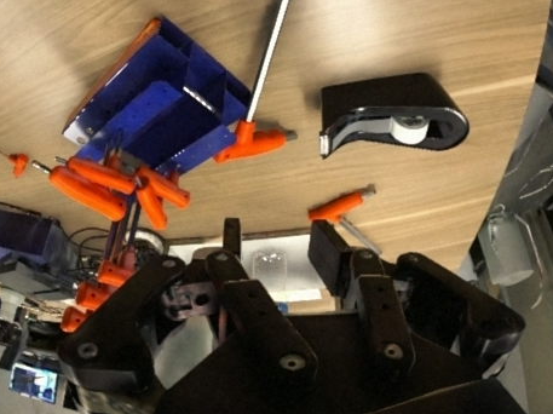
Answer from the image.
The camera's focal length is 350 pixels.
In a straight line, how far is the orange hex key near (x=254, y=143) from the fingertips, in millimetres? 206
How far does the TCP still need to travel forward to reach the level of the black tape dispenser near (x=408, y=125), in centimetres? 15.3
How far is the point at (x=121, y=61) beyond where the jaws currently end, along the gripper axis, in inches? 7.4
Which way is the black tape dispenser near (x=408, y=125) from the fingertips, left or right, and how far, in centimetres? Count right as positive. 16.0
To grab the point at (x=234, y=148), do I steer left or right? left
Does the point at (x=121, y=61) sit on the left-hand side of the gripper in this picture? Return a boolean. true
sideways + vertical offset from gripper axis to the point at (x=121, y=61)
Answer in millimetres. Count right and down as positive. [-121, -91]
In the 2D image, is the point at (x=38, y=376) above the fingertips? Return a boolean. false
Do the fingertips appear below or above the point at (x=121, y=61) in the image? below
